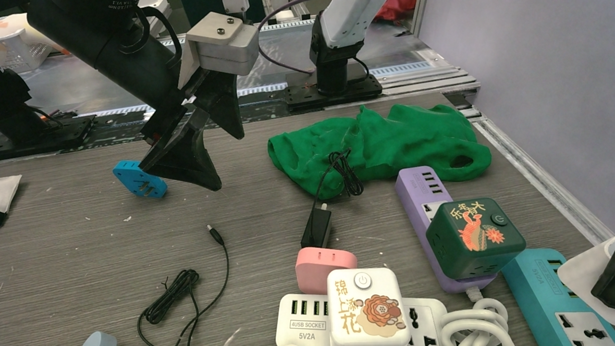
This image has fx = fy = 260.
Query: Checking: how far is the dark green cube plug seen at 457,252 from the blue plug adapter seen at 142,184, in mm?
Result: 400
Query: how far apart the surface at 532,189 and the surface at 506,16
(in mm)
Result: 327
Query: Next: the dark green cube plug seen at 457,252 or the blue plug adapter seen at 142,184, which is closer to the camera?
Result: dark green cube plug
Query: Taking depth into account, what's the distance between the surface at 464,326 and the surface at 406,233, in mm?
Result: 130
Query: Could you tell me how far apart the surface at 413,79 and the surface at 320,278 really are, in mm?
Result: 515
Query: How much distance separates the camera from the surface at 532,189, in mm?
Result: 362
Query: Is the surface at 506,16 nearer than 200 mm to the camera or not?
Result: No
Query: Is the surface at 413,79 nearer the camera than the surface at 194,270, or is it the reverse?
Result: surface at 194,270
